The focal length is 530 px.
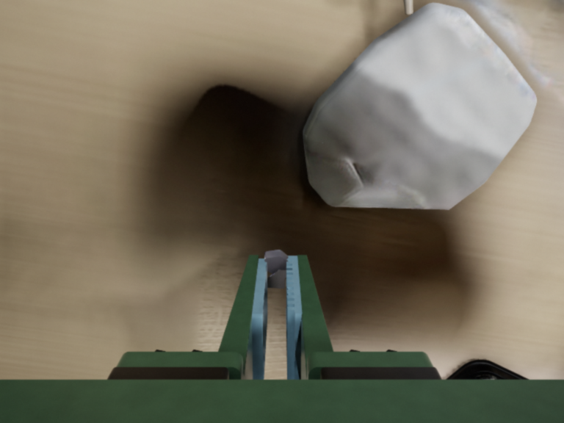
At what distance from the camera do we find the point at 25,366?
26.3cm

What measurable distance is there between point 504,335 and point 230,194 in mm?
144

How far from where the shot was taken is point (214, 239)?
216 millimetres

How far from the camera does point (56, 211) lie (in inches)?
8.23

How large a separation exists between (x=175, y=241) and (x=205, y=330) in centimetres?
5.2

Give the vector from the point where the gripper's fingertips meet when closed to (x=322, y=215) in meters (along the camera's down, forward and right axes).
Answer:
(-0.026, 0.016, 0.017)

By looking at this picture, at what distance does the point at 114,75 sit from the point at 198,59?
29mm

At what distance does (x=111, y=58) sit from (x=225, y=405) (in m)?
0.13

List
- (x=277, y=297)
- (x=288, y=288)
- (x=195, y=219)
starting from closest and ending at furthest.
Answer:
1. (x=288, y=288)
2. (x=195, y=219)
3. (x=277, y=297)

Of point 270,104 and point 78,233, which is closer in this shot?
point 270,104

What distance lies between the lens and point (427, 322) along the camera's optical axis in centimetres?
24.2

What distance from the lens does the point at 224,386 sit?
0.315 ft

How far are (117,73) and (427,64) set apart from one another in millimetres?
100

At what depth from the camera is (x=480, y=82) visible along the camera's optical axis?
6.65 inches

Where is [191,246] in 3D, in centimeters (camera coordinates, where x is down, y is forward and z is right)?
(1.4, 21.8, -3.7)

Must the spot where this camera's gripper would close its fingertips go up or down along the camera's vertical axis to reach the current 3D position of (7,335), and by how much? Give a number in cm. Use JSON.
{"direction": "down", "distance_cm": 3.1}

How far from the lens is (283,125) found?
18.7 centimetres

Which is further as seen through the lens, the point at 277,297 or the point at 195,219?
the point at 277,297

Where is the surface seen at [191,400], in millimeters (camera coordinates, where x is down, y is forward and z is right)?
(33, 92, -16)

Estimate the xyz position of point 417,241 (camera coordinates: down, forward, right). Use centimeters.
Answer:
(1.2, 21.6, 5.5)

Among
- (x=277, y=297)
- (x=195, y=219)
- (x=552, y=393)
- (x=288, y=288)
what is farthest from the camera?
(x=277, y=297)

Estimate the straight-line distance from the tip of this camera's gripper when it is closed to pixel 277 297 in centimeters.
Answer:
4.3

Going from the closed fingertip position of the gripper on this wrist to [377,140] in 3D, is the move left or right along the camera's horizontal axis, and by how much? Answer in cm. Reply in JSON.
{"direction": "right", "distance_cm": 3.4}

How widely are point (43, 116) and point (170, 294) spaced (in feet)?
0.30

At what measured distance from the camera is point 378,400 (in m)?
0.09

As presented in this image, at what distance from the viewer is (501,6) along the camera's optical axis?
0.537 feet
